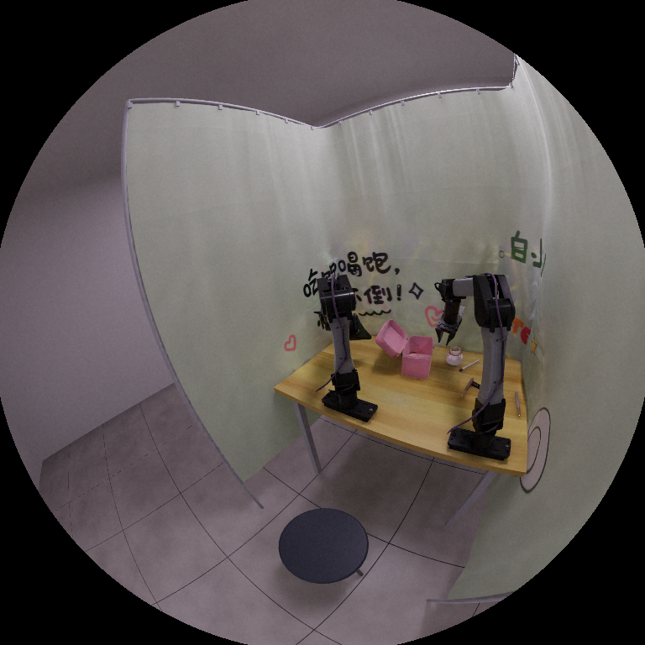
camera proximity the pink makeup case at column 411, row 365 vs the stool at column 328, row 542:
the stool
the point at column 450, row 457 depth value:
49.7 centimeters
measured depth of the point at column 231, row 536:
79.9 centimeters
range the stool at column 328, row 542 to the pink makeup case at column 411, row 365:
73.9 centimeters
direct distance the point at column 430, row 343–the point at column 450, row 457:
56.0 centimeters
